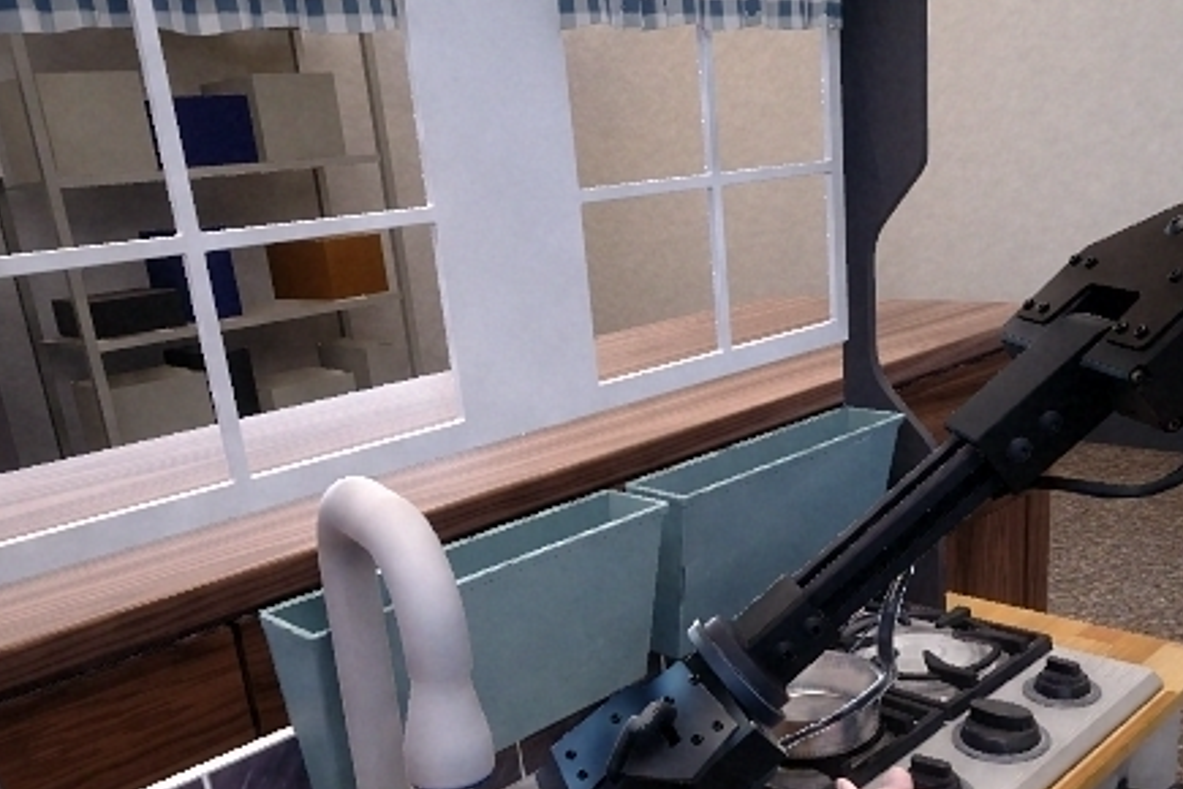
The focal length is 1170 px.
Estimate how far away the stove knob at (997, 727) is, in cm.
67.7
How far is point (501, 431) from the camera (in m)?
0.68
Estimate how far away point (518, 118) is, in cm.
65.0
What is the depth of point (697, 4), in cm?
71.6
